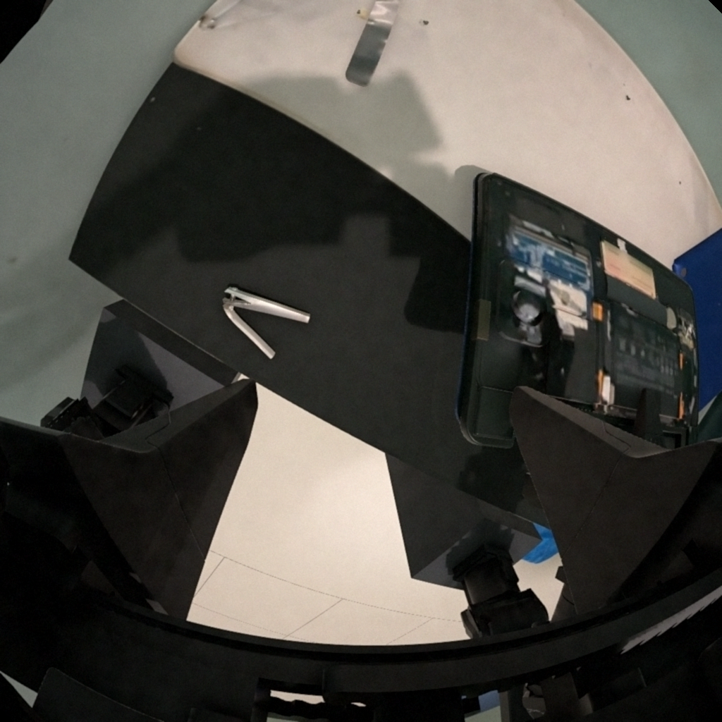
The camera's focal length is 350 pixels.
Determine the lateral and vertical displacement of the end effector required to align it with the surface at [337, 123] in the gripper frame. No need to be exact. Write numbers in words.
left by three centimetres; up by thirteen centimetres
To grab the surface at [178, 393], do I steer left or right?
left
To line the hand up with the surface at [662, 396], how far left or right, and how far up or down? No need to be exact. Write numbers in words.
right by twenty-two centimetres; down by five centimetres
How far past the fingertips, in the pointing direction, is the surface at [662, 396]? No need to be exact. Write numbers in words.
seven centimetres
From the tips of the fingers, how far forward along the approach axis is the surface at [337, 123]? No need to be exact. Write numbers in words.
sixteen centimetres
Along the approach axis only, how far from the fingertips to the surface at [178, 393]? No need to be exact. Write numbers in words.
fifteen centimetres
